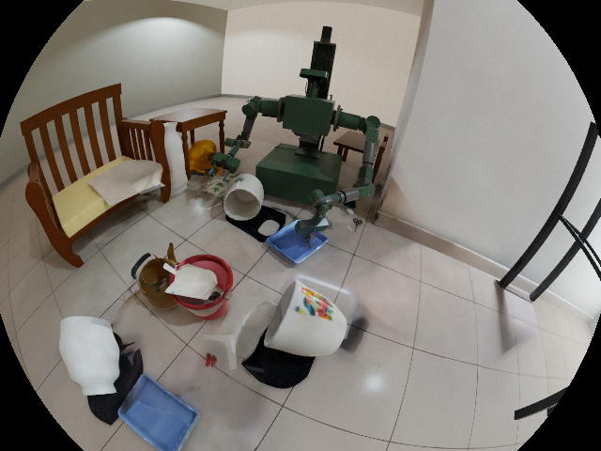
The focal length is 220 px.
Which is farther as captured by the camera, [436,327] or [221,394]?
[436,327]

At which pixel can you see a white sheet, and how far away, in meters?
[199,284], 0.658 meters

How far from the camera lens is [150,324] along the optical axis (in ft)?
2.14

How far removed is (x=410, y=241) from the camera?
1.29m

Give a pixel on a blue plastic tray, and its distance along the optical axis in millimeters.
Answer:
(163, 412), 413 millimeters

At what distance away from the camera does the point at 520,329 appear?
0.74 metres

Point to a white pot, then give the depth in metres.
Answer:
[293, 333], 0.556 metres

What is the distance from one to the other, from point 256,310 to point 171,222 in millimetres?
761

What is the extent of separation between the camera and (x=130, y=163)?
1073mm

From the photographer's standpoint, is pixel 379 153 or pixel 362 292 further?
pixel 379 153

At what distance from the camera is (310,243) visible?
3.703ft

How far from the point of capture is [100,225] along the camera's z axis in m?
0.98

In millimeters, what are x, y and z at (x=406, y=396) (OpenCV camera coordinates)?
(397, 644, 560)

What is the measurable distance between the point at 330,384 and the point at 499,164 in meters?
1.35

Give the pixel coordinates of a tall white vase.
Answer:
(173, 139)

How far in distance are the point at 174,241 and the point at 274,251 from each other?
0.55 meters

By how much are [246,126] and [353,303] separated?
1.30 metres

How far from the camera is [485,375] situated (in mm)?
573

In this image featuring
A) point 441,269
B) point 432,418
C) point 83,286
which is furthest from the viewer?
point 441,269

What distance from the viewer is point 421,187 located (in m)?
1.11

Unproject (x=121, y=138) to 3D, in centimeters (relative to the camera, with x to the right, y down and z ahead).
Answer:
(-136.3, -66.2, 114.8)
